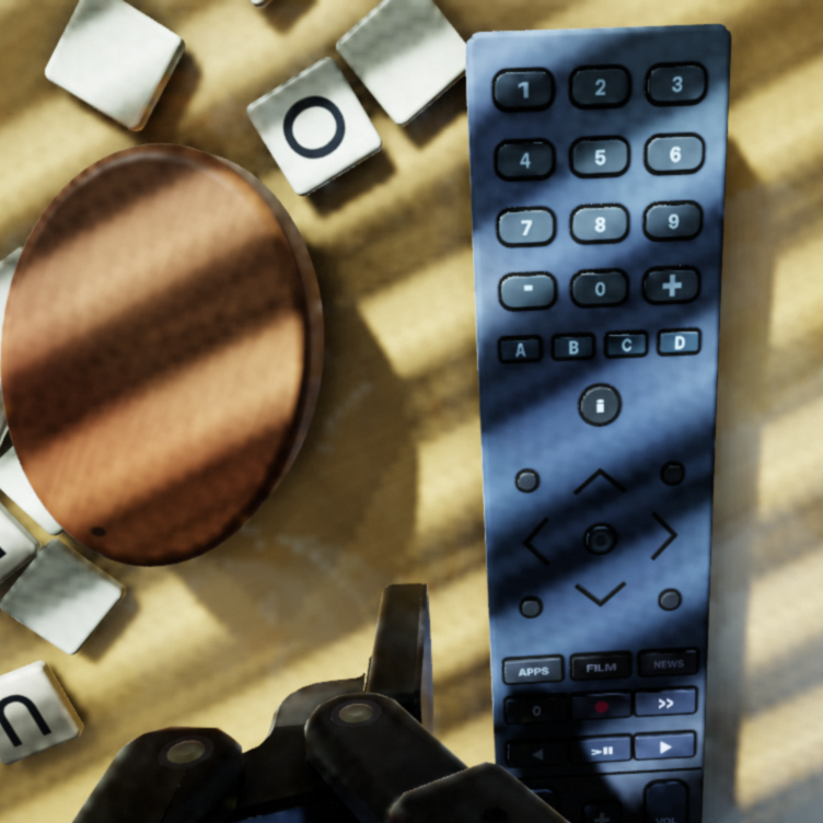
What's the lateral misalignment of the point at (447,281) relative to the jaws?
left by 31 mm
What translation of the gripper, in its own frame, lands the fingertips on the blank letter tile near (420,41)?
left by 36 mm; up by 95 mm; forward by 35 mm
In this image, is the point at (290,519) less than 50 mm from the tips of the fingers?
no
